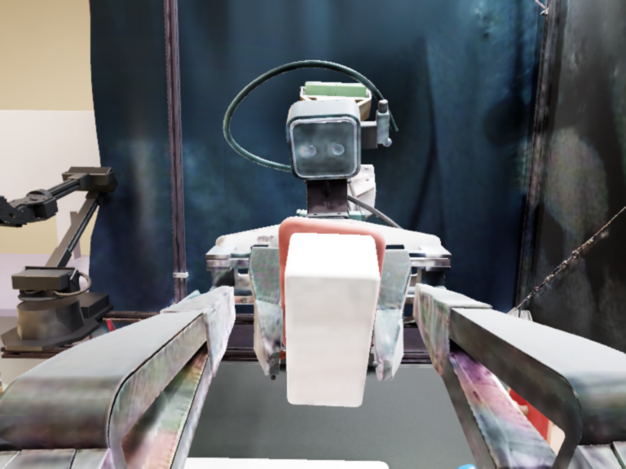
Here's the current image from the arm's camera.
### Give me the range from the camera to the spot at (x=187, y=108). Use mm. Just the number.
852

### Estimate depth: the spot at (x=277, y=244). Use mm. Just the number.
262

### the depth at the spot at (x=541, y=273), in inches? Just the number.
33.2

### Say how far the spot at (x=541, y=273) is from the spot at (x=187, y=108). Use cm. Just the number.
81.0

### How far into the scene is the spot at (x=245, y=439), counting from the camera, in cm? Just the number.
52.6

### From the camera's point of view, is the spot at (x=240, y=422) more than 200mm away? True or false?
True

